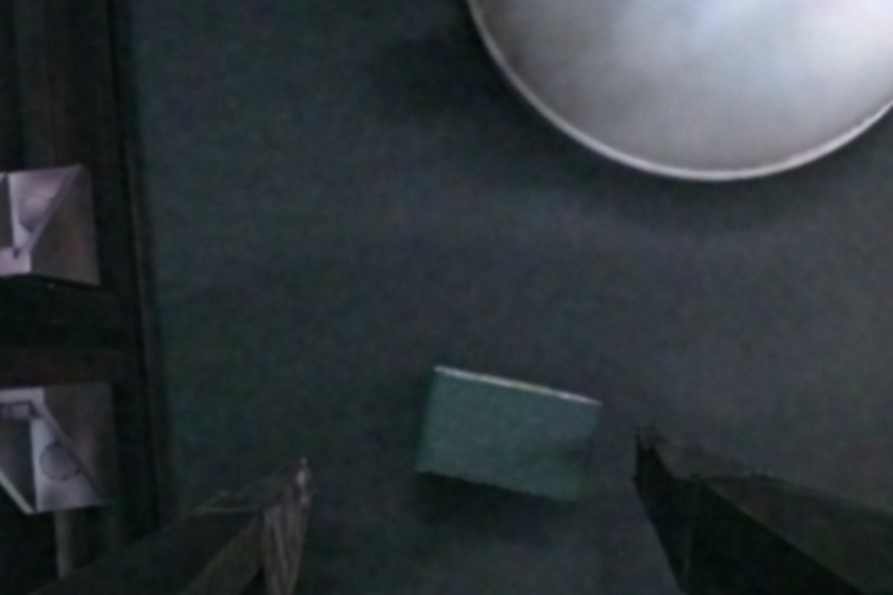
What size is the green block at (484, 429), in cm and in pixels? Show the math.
Actual size: about 3.7 cm
Edges: (422, 416), (594, 452)
Size in pixels = sqrt((594 - 422)^2 + (452 - 416)^2) = 176 px
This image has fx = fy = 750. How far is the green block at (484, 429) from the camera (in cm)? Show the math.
Depth = focal length * actual size / size in pixels = 750 * 3.7 / 176 = 15.8 cm
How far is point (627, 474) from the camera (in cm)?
19.1
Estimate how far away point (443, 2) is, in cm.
19.8
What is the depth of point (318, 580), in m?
0.190
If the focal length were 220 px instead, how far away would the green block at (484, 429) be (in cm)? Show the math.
Depth = focal length * actual size / size in pixels = 220 * 3.7 / 176 = 4.6 cm
